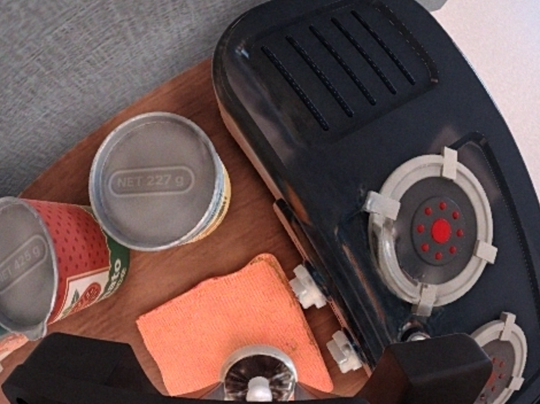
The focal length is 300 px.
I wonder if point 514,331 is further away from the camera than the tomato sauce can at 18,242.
Yes
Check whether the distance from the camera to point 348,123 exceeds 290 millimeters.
No
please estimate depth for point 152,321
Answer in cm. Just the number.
17
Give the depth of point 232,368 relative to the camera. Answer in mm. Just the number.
146
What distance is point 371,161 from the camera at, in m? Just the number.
0.14
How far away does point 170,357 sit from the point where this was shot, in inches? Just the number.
7
